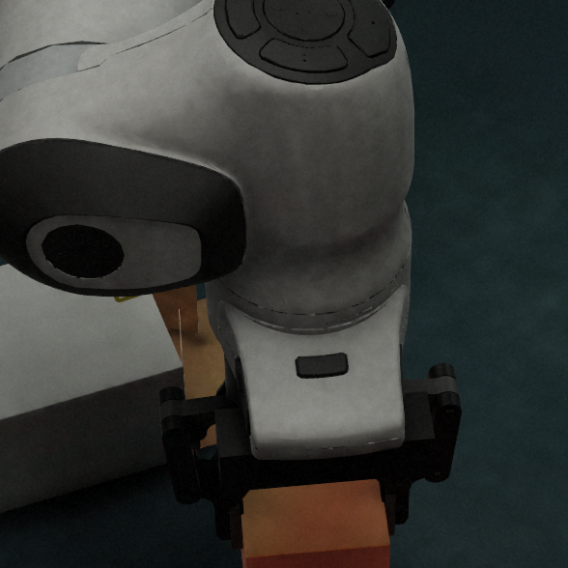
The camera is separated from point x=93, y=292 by 1030 mm.
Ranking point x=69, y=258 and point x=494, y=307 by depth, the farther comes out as point x=494, y=307.
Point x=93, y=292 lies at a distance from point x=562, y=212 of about 545 mm.
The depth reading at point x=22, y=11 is 1044 mm.
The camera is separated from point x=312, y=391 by 1056 mm.
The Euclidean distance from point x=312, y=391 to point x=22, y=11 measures 195 mm.
